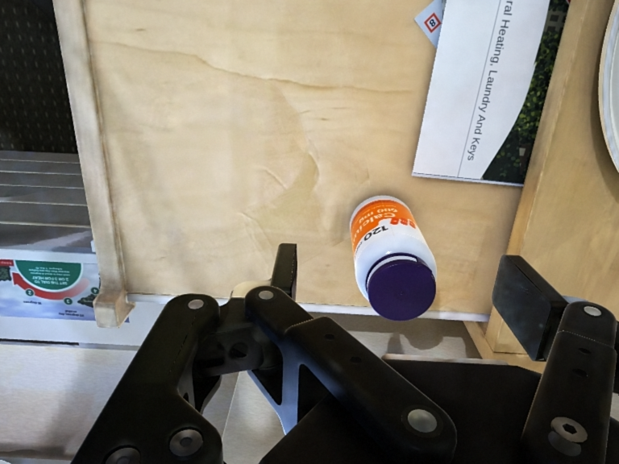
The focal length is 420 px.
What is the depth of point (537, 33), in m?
0.272
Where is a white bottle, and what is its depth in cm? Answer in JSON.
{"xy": [373, 231], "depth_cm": 26.6}
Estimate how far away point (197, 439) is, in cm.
7.0
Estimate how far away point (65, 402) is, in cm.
42.4
